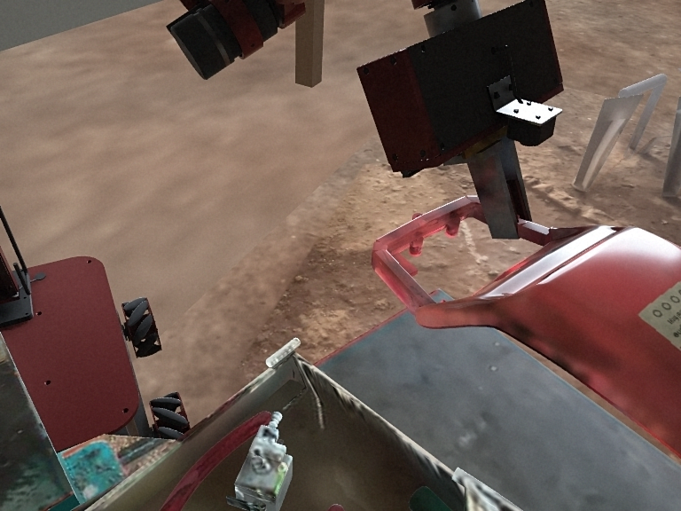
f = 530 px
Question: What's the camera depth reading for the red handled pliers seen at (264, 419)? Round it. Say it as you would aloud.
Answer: Thirty-eight centimetres.

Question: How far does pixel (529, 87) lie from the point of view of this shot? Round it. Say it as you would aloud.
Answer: Thirty-nine centimetres.

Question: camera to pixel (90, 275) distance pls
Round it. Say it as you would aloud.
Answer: One hundred forty-three centimetres.

